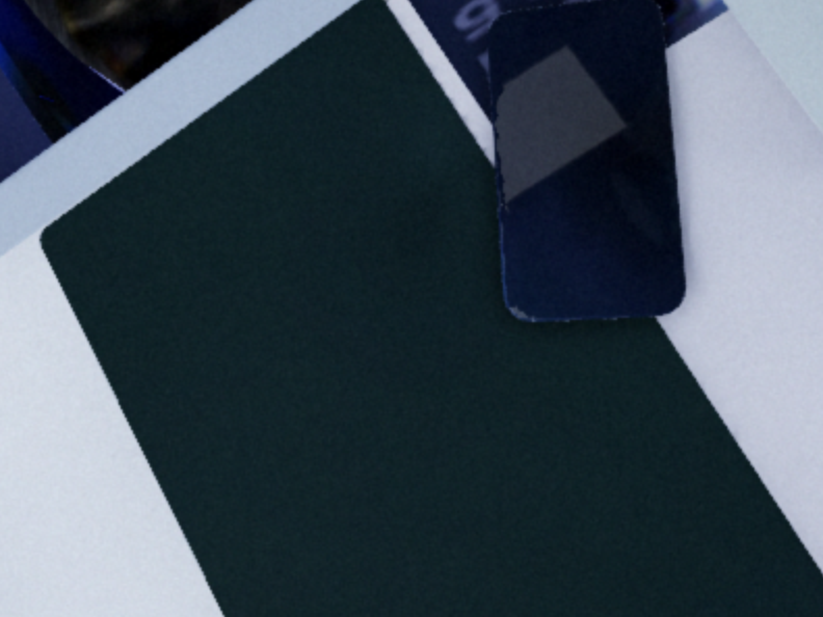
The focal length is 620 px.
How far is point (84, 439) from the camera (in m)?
0.349
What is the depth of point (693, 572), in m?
0.287
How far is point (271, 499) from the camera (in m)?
0.325
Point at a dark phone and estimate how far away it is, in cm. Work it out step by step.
Location: (624, 242)
Edge pixels: (572, 2), (597, 319)
Size in pixels = sqrt((597 - 572)^2 + (319 - 2)^2) = 318 px
Real size: about 15.5 cm
Depth = focal length * real size / size in pixels = 620 * 15.5 / 318 = 30.2 cm
